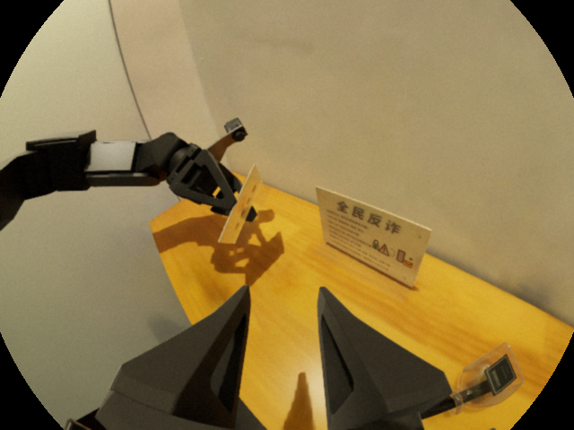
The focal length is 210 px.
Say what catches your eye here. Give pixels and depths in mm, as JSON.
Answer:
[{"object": "clear glass reed diffuser", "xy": [465, 378], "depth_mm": 103}, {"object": "acrylic sign", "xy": [360, 235], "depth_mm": 252}]

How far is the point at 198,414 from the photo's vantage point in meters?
0.034

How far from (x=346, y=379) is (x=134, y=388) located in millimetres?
81

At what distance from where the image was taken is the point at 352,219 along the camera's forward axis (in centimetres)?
24.8

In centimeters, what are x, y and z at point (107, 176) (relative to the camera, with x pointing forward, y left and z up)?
(27.0, 30.7, 6.7)

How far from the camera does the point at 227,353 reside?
79 mm

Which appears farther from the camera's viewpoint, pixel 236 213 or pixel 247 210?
pixel 247 210

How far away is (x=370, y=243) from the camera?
0.245 m

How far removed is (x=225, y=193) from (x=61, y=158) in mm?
325

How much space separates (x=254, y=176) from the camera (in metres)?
0.261

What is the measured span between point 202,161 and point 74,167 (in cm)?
26.1

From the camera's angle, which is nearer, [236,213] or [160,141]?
[236,213]

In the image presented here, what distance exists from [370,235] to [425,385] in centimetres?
21.9

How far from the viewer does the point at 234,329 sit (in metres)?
0.072

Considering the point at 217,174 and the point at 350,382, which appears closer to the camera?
the point at 350,382

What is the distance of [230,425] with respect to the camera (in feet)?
0.176

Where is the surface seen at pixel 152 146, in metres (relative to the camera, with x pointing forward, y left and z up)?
(0.303, 0.231, 0.118)

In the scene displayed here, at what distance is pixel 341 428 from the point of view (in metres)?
0.046
